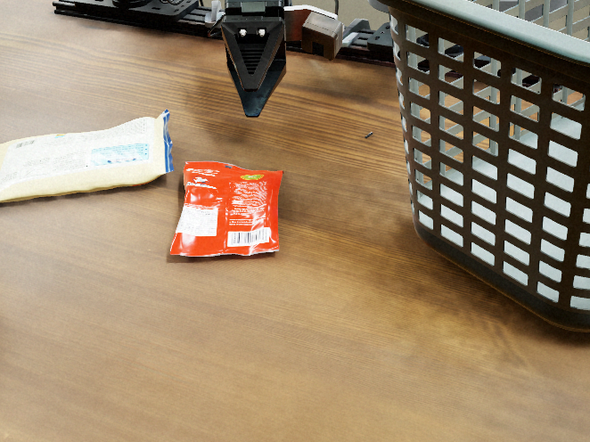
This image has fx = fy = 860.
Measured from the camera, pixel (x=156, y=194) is 95.0 cm away.
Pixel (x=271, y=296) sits 80.0 cm from the camera.
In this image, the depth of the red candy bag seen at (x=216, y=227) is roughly 86.2 cm.
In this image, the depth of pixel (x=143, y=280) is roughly 83.0 cm.
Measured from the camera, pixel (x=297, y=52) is 121.4 cm away.
